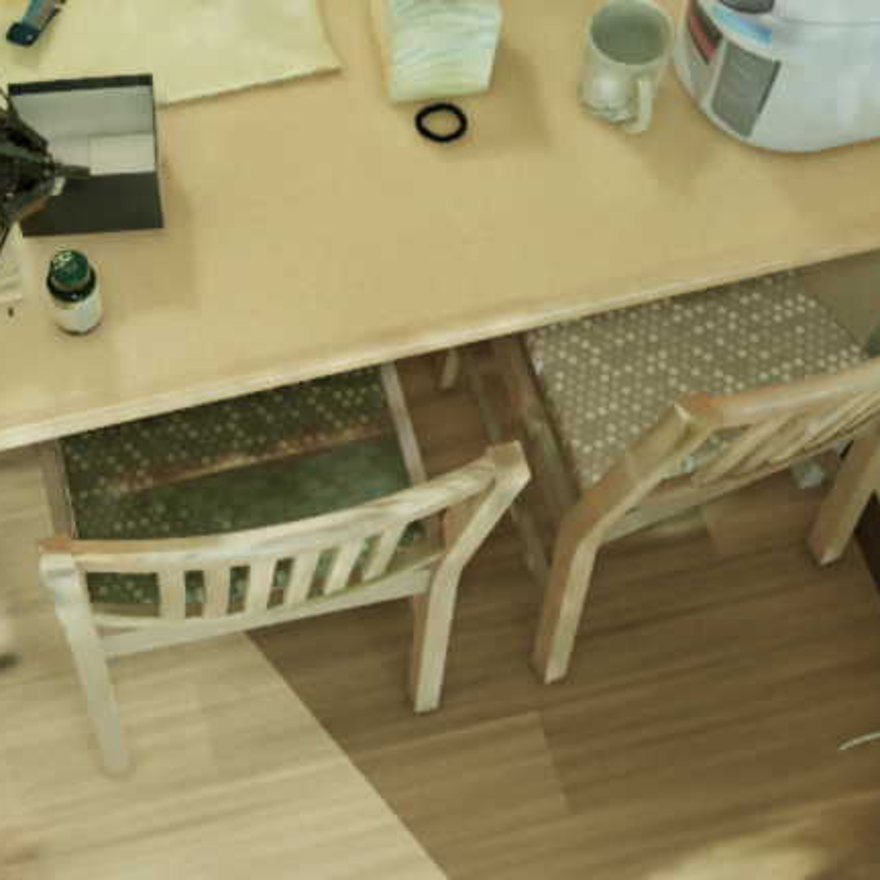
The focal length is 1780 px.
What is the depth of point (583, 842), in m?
2.385
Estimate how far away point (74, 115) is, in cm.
189.3
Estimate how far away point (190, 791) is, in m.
2.433
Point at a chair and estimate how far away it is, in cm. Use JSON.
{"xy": [351, 491], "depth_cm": 212.7}
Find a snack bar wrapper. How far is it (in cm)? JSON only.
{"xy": [35, 23], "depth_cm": 198.3}
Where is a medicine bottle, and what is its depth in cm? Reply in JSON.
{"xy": [82, 310], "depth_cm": 180.8}
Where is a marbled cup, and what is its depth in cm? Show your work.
Pixel: (630, 82)
Opposite edges: (582, 47), (661, 73)
Span in pixels = √((661 − 582)² + (73 − 47)²) = 83 px
True span ≈ 8.6 cm
Depth = focal length × true span / span in pixels = 1780 × 8.6 / 83 = 184.4 cm
